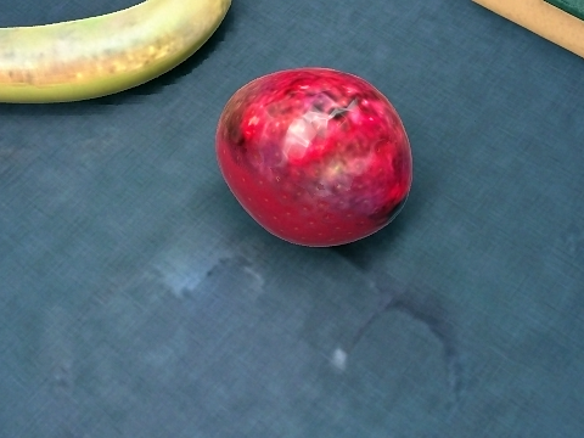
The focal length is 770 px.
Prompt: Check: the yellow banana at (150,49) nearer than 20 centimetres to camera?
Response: No

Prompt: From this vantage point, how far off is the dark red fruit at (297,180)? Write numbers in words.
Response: Thirty centimetres

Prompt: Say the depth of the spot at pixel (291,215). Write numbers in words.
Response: Thirty-one centimetres

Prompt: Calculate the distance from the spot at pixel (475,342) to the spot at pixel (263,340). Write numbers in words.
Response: Nine centimetres

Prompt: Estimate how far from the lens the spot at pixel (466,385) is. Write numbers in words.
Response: Thirty-two centimetres

